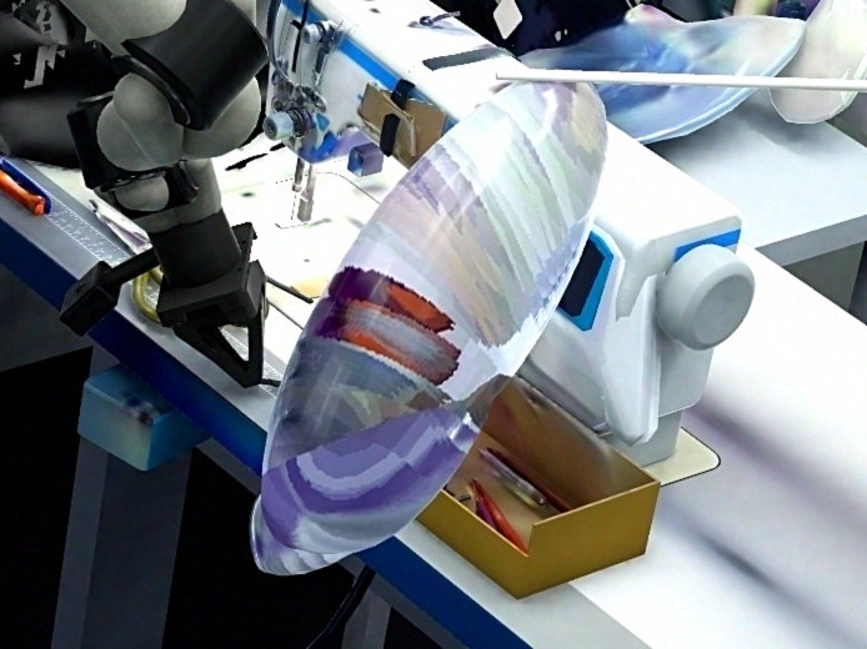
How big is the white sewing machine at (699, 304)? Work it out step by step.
Real span ≈ 7.3 cm
Edge pixels: (676, 341), (734, 253)
Apparent span = sqrt((734 - 676)^2 + (341 - 253)^2) = 105 px
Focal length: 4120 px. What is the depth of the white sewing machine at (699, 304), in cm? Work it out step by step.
Distance = focal length * real span / apparent span = 4120 * 7.3 / 105 = 286.4 cm
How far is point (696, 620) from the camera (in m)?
2.83
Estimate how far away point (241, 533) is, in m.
4.20
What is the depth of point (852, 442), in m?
3.07
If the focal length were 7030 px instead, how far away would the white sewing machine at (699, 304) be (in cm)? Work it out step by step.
Distance = focal length * real span / apparent span = 7030 * 7.3 / 105 = 488.8 cm
